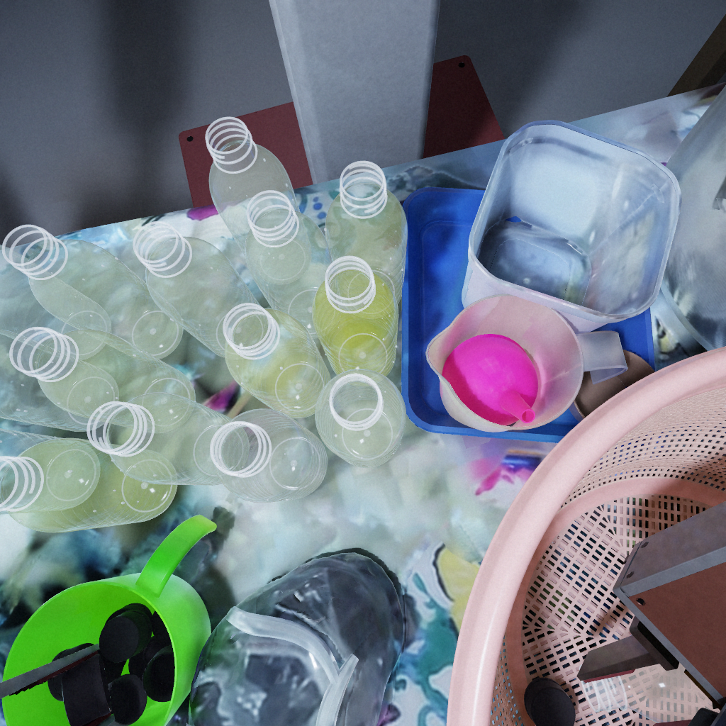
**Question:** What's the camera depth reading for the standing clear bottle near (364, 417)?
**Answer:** 44.4 centimeters

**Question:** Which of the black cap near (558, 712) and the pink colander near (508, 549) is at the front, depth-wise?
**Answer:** the pink colander

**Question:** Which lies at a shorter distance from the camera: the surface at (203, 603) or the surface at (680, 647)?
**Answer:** the surface at (680, 647)

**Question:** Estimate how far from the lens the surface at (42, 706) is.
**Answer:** 34.6 centimeters

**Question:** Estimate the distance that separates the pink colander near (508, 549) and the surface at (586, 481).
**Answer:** 19.0 centimeters

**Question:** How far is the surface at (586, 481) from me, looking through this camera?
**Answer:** 37.0 centimeters

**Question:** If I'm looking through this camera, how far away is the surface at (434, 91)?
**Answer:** 90.6 centimeters

